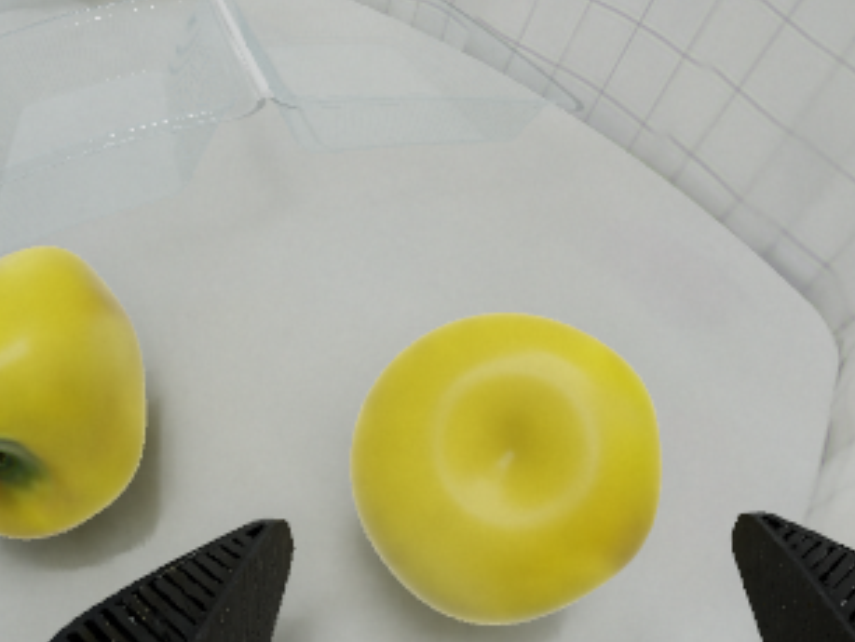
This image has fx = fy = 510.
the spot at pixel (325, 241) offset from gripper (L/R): left 8 centimetres
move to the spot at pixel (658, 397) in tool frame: right 7 centimetres, down 4 centimetres, forward 10 centimetres
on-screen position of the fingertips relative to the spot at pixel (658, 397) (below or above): below
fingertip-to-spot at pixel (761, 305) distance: 26 centimetres
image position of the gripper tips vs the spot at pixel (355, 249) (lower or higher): lower
